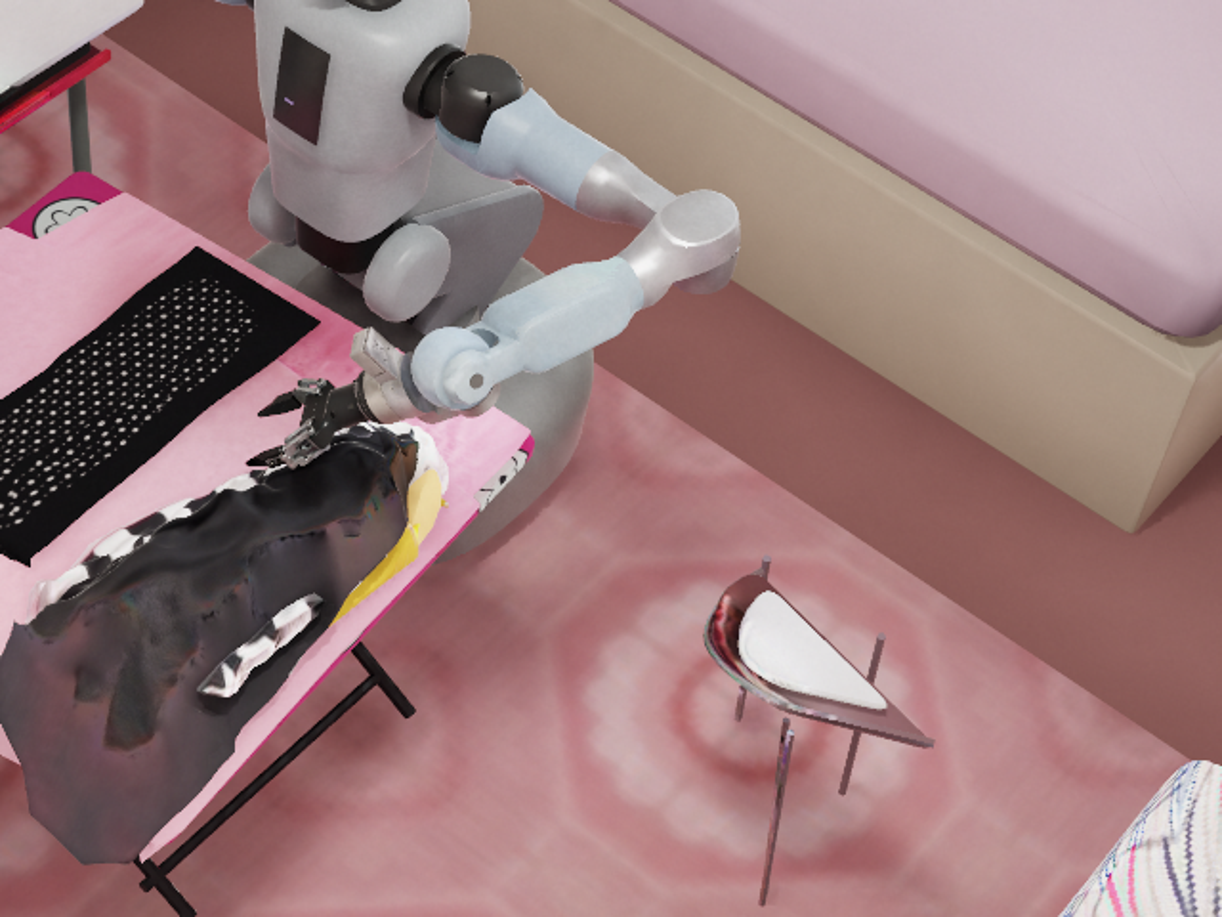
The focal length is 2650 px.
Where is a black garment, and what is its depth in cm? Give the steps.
Position in the image: (123, 667)
Endpoints: (26, 788), (374, 430)
Size in pixels = √((374 − 26)² + (788 − 430)²) = 499 px
True size ≈ 63.7 cm
Depth = focal length × true size / size in pixels = 2650 × 63.7 / 499 = 338.3 cm
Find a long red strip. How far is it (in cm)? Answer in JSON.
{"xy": [16, 109], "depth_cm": 360.1}
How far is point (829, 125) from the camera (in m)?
4.119
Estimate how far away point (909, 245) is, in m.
4.130
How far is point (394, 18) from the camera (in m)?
3.303
